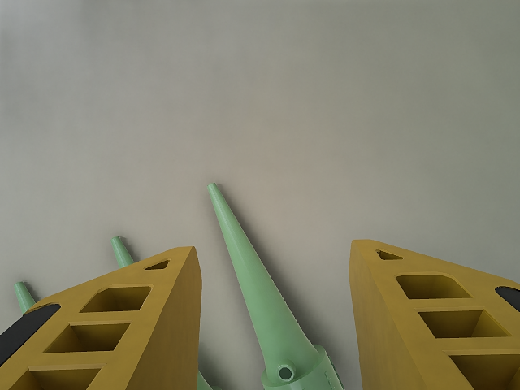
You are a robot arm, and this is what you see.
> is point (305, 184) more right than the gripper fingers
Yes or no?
Yes
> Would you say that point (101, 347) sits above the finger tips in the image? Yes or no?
No
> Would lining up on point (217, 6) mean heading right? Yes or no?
No
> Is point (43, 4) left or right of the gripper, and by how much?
Left 94 millimeters
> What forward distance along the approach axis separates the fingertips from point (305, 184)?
59 millimeters
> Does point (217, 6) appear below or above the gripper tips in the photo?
Above
